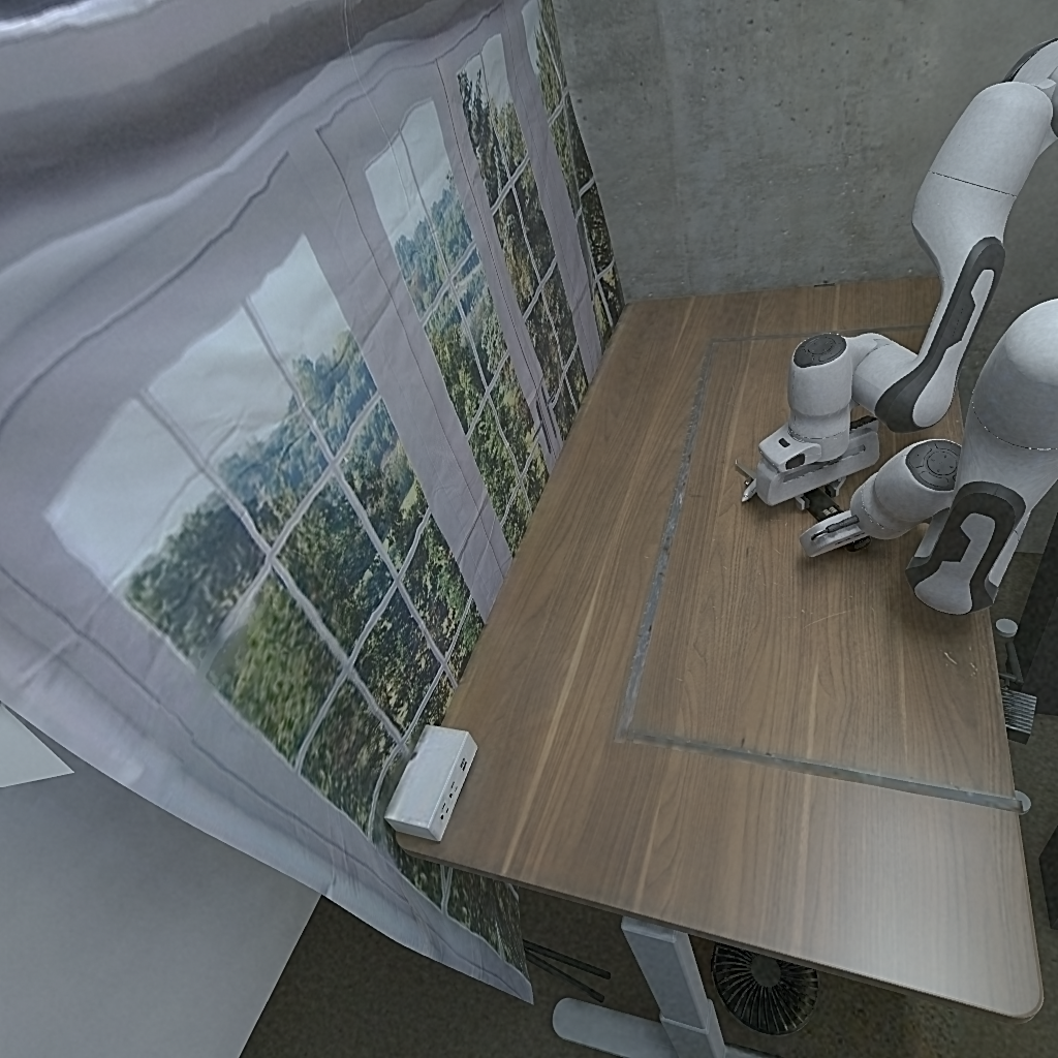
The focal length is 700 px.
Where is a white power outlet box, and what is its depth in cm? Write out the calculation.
Pixel: (429, 802)
Edges: (405, 770), (460, 792)
Size in pixels = sqrt((460 - 405)^2 + (792 - 770)^2) = 59 px
Real size ≈ 8.2 cm
Distance from the camera = focal length * real size / size in pixels = 700 * 8.2 / 59 = 97.3 cm
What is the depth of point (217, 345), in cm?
60.4
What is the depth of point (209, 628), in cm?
61.3
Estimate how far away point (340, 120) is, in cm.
76.9
